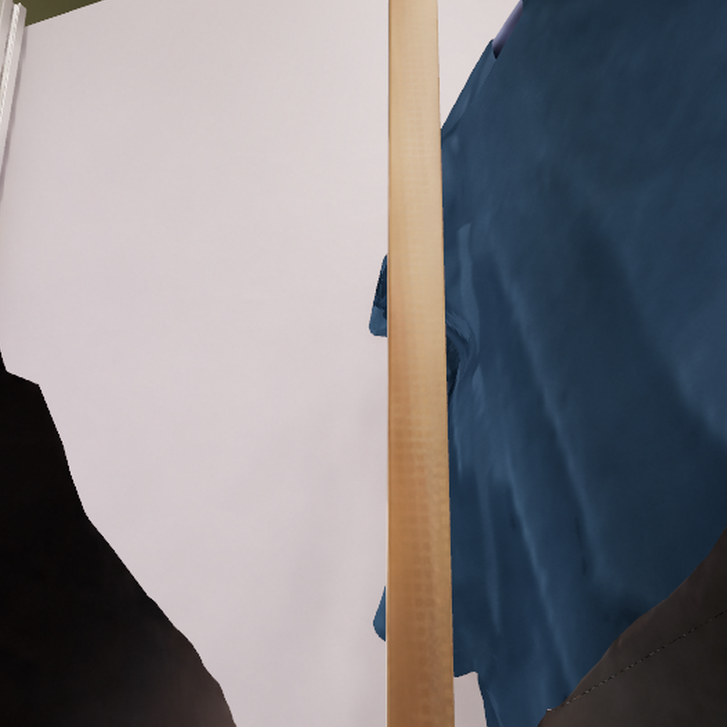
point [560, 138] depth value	17.0 centimeters.
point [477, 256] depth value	21.8 centimeters.
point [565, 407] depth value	16.4 centimeters.
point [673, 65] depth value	12.9 centimeters.
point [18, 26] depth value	66.1 centimeters.
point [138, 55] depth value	59.9 centimeters.
